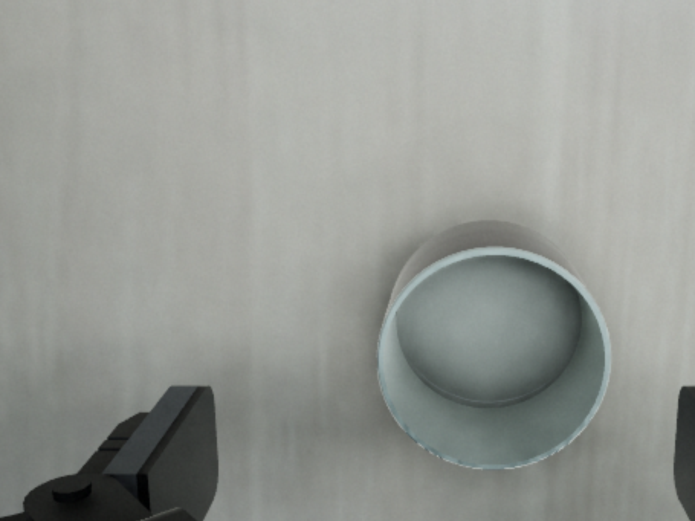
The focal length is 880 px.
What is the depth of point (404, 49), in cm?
24.2
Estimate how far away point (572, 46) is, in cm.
24.1
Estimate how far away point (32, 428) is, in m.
0.268
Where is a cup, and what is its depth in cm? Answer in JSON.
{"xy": [535, 372], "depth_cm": 25.8}
